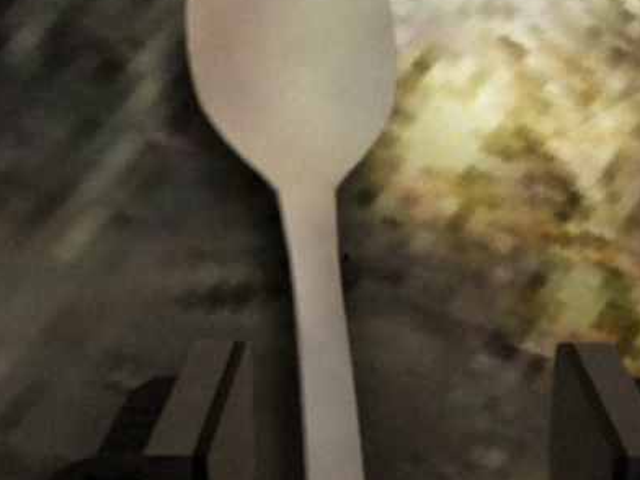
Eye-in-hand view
the surface at 637,474 vs the surface at 67,325 farther: The surface at 67,325.
depth reading for the surface at 102,426: 6.9 inches.
lens-to-surface at 136,203 distance: 7.2 inches.
point-to-point distance the surface at 637,474–the surface at 433,278: 2.9 inches.
dist the surface at 418,56 to the surface at 102,426: 3.1 inches.
the surface at 271,369 depth: 7.2 inches.
the surface at 271,369 to the surface at 136,203 straight line: 1.3 inches.
the surface at 418,56 distance to camera: 7.8 inches.
